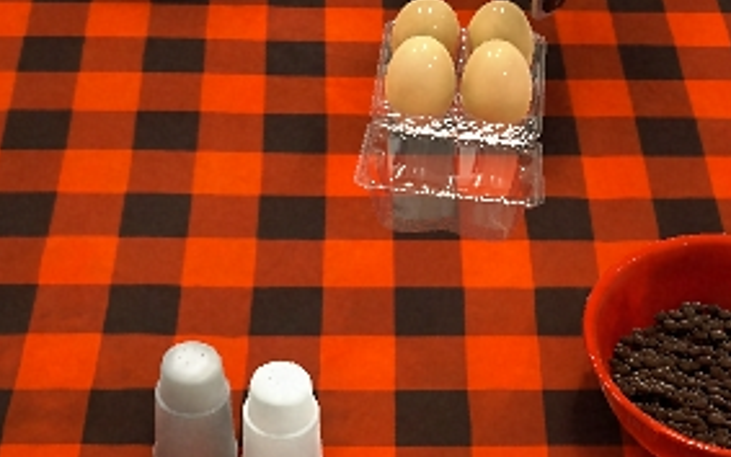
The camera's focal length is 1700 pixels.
(1) Next: the point at column 461, row 264 or the grey container at column 197, row 388, which is closer to the camera? Answer in a sentence.
Solution: The grey container at column 197, row 388 is nearer.
(2) What is the distance between the camera and the clear egg carton at column 417, row 153 in inches? Tell me briefly.
Solution: About 41.2in from the camera.
(3) Of the point at column 326, row 125 and the red bowl at column 672, row 277, which one is farther from the camera? Tell me briefly.
Solution: the point at column 326, row 125
(4) The point at column 634, row 396 closer than the point at column 14, row 161? Return a boolean.
Solution: true
(5) How far off is the point at column 484, row 378 from whoever took this picture in inches? Answer in a sentence.
Solution: The camera is 36.6in from the point at column 484, row 378.
(6) Find the depth of the point at column 582, row 125. [inches] Tell me briefly.
Solution: About 43.3in from the camera.
